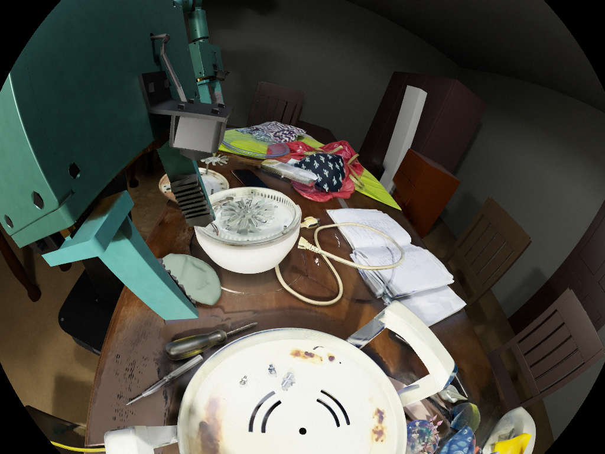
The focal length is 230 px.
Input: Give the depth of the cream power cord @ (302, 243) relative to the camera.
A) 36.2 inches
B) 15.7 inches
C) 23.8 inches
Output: B
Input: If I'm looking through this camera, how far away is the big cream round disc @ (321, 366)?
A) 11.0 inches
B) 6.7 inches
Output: A
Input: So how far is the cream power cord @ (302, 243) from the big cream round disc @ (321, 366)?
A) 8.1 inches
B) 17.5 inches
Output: A
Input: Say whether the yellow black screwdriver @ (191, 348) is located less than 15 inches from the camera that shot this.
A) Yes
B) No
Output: A
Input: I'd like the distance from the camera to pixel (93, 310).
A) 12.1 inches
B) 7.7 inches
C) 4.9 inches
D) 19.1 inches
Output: D
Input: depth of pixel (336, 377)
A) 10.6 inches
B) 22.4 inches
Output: A
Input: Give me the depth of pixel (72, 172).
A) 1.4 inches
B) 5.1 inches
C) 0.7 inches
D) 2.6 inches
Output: A
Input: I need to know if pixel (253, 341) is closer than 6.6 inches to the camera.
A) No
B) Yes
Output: A
